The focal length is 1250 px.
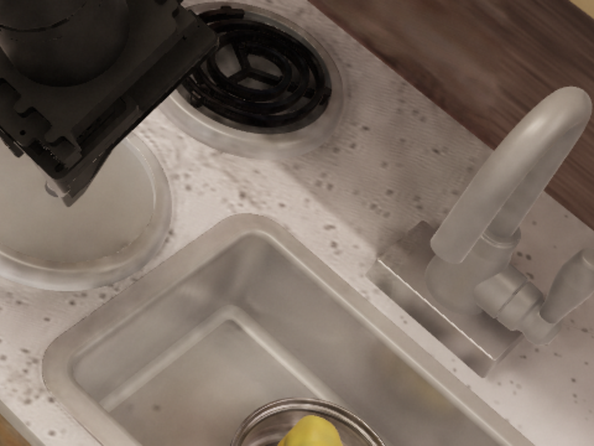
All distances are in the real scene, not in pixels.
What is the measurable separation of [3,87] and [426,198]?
1.102 feet

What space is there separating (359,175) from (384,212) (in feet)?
0.103

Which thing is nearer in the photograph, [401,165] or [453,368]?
[453,368]

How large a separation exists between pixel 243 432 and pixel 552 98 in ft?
0.843

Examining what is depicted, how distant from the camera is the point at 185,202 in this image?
739 mm

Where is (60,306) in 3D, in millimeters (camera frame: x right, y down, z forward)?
(-127, 45, 667)

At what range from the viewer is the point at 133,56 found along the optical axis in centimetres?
53.9

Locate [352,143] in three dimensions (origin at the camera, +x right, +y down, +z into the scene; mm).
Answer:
(36, -52, 813)

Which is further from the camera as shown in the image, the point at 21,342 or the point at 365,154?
the point at 365,154

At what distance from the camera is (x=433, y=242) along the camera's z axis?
0.607m

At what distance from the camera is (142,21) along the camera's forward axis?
21.41 inches

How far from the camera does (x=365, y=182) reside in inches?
31.27

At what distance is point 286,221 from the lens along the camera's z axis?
75.4 cm

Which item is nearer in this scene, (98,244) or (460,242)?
(460,242)

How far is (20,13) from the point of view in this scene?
0.470 metres

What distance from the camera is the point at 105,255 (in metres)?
0.690

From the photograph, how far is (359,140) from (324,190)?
55 mm
